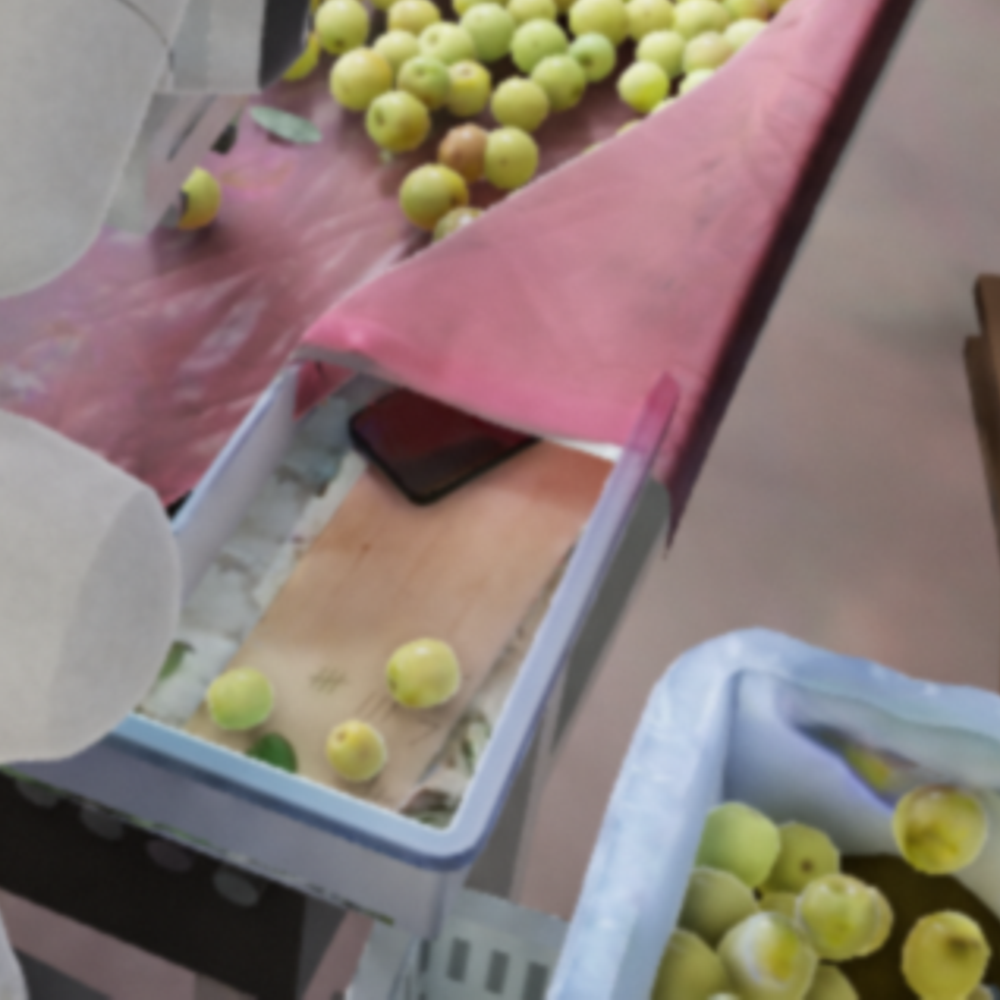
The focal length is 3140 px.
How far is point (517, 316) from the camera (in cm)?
166.6
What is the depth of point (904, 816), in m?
1.39
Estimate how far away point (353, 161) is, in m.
1.86
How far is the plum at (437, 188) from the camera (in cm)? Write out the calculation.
Real span ≈ 3.8 cm
Edge pixels: (405, 214), (458, 173)
Span in the image = √((458 − 405)² + (214 − 173)²) = 67 px
Distance = focal length × real span ÷ span in the image = 3140 × 3.8 ÷ 67 = 178.1 cm
